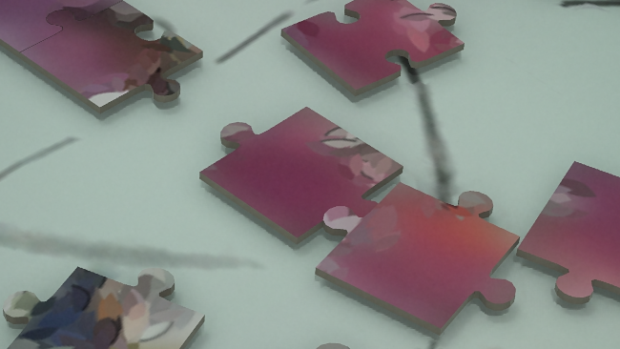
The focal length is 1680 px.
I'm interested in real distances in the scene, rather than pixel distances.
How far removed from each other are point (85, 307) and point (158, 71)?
7.7 centimetres

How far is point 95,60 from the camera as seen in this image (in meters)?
0.38

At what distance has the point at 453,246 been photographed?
342mm

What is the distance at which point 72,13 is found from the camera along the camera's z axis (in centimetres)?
39.7

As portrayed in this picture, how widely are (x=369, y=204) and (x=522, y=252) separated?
0.03m

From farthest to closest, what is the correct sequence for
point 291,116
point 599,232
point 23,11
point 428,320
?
point 23,11 > point 291,116 > point 599,232 > point 428,320

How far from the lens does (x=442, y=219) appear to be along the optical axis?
0.35m

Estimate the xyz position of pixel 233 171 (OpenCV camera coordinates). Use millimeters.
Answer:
(-16, -1, 356)

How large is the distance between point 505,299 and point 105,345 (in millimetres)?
79

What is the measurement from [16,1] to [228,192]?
8.4 cm

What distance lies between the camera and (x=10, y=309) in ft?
1.05

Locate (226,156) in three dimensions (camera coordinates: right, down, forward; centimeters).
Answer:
(-1.8, -0.4, 35.9)

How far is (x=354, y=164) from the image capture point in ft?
1.18

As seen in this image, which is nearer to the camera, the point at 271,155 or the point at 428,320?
the point at 428,320

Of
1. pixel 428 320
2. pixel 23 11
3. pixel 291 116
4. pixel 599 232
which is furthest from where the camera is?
pixel 23 11

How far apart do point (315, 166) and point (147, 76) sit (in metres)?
0.05

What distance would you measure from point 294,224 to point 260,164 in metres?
0.02

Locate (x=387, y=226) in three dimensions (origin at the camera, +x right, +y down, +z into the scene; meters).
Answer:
(0.016, 0.011, 0.345)

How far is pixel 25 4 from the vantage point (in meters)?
0.40

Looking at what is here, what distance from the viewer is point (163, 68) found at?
382 millimetres

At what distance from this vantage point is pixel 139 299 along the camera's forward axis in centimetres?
32.5

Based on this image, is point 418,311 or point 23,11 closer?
point 418,311
